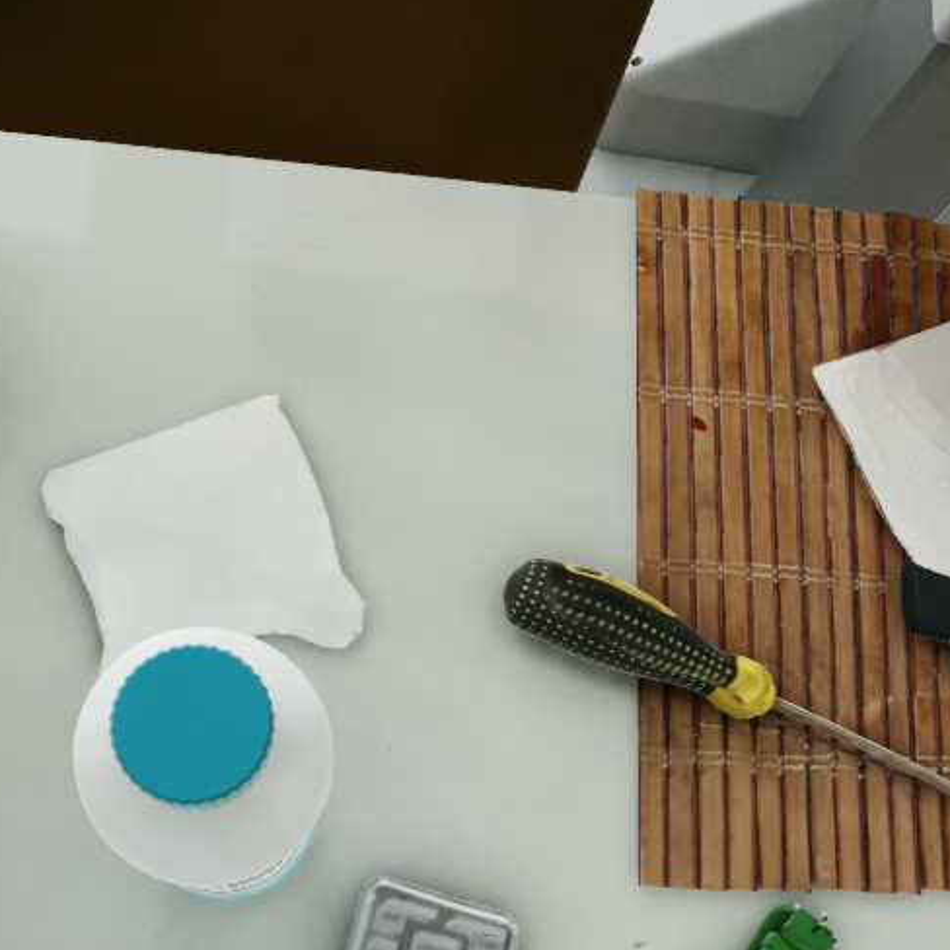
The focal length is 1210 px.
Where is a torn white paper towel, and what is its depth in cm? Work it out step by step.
Pixel: (238, 522)
Edges: (89, 592), (326, 514)
Span in pixels = sqrt((326 - 89)**2 + (592 - 514)**2) = 250 px
True span ~ 9.9 cm
Distance = focal length * true span / span in pixels = 1210 * 9.9 / 250 = 47.9 cm
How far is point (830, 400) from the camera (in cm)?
53.2
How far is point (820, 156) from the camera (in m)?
1.075
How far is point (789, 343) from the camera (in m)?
0.552
